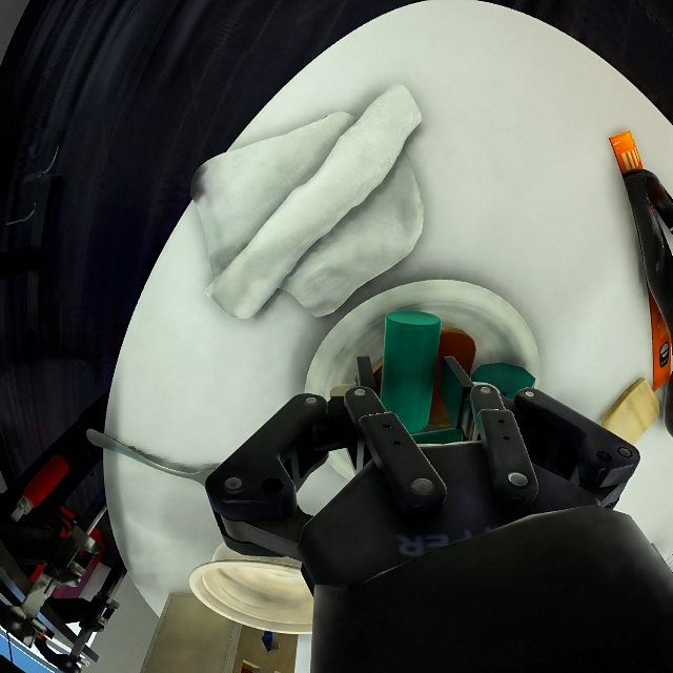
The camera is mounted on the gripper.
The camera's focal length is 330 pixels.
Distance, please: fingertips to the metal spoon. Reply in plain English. Distance is 257 mm.
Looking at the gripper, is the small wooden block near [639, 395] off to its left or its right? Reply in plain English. That's right.
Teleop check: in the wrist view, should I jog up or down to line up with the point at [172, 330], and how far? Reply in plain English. 12 mm up in the wrist view.
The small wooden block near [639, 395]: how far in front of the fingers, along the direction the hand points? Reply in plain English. Approx. 21 mm.
